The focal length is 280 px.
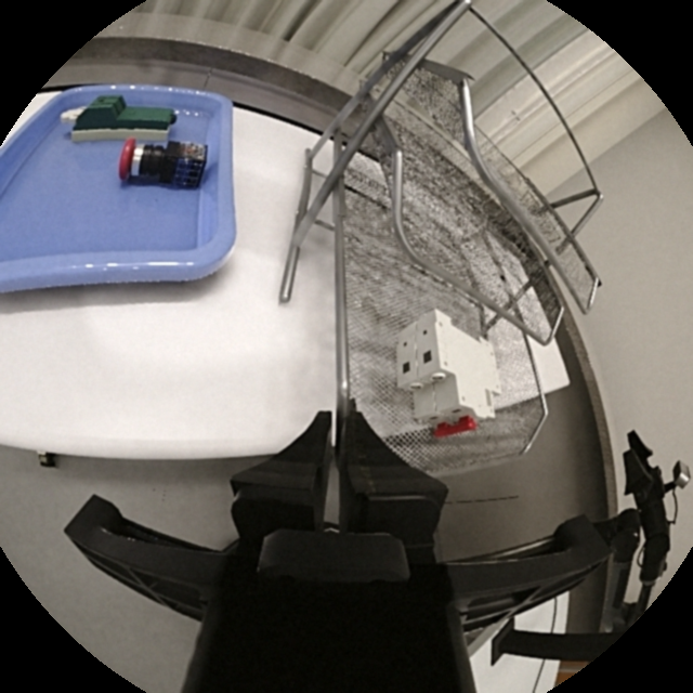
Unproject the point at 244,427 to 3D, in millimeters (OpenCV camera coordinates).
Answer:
(-62, 49, 154)

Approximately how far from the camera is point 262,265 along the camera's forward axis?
0.689 feet

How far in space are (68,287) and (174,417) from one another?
11.9 centimetres

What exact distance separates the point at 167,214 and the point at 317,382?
183 mm

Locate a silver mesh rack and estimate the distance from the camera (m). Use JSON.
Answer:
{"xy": [391, 142], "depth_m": 0.122}

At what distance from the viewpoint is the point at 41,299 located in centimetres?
9.8

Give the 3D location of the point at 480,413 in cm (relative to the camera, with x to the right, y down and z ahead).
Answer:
(8.1, 4.0, 15.0)

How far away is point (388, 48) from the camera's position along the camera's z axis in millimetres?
532

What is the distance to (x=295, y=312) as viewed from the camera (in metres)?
0.210

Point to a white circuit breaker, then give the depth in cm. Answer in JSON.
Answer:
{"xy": [431, 360], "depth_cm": 15.2}

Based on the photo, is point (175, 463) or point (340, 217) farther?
point (175, 463)

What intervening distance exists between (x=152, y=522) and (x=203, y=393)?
32.51 inches

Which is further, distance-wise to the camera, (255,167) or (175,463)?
(175,463)

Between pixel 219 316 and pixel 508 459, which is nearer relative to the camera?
pixel 219 316

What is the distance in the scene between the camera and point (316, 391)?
193mm

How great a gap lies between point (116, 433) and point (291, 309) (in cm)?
15.2

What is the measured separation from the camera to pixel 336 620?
0.083 feet

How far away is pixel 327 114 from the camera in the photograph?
1.168 ft

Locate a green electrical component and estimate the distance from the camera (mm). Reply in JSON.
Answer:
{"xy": [154, 118], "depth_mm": 164}

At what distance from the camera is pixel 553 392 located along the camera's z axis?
2.556 feet
